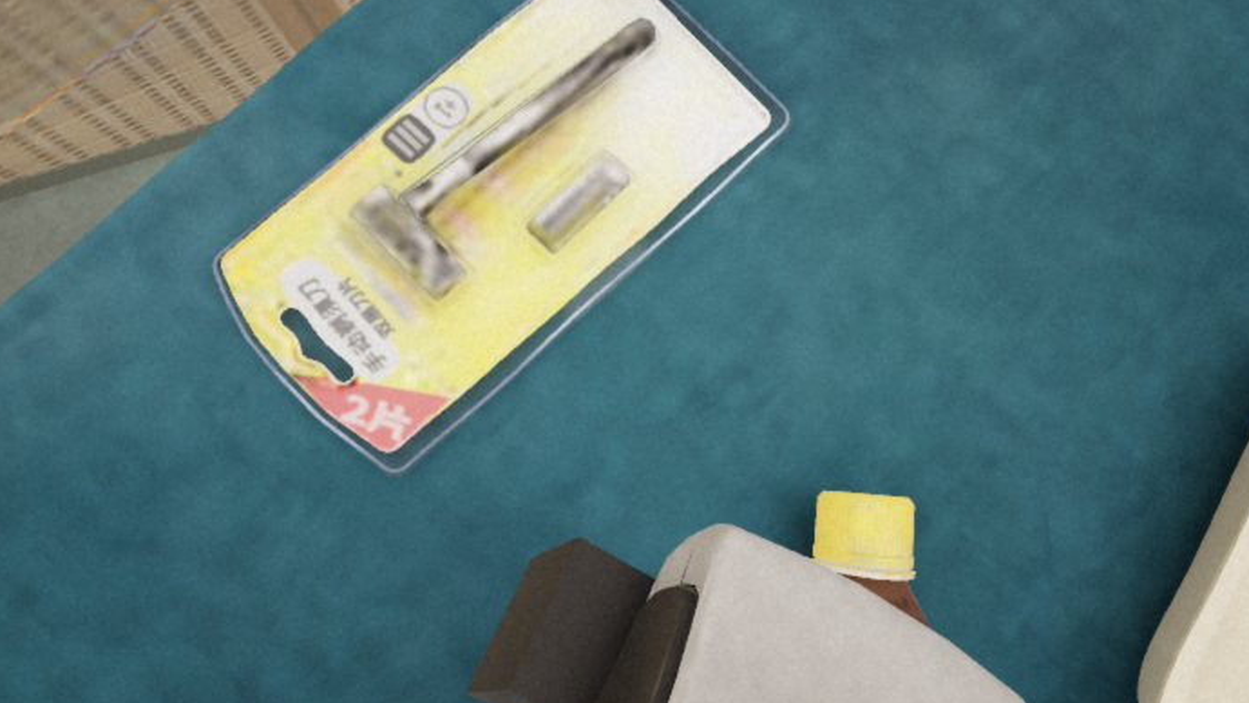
Along the viewing direction, how far away is the razor package?
32.4cm
For a two-finger grasp, how wide is the razor package?
10.3cm
Need to know how long the razor package is before moving on.
19.8cm
